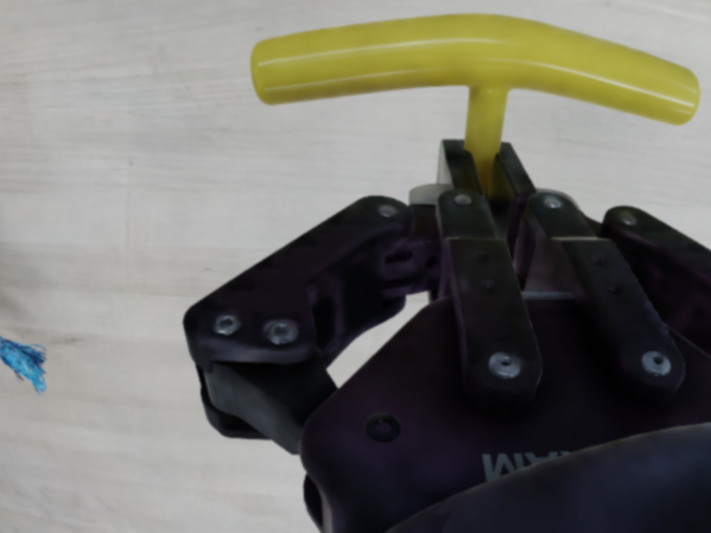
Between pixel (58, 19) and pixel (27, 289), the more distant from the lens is pixel (27, 289).
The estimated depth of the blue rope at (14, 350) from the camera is 35 cm.
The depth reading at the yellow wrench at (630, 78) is 13 cm.
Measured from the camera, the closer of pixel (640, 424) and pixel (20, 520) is pixel (640, 424).
